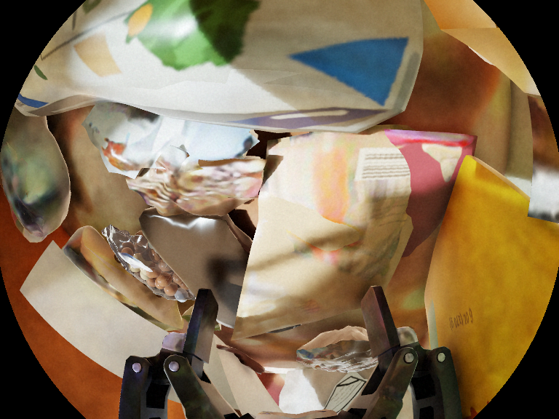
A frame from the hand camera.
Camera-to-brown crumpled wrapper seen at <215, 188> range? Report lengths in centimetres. Roughly 5.9 centimeters
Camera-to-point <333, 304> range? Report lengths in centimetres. Roughly 9.8 centimeters
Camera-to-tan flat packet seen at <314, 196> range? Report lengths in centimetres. Roughly 6.7 centimeters
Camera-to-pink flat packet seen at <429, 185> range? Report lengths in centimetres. Roughly 7.1 centimeters
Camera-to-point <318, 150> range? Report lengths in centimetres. Roughly 6.2 centimeters
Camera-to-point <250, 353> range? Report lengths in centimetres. Roughly 23.5 centimeters
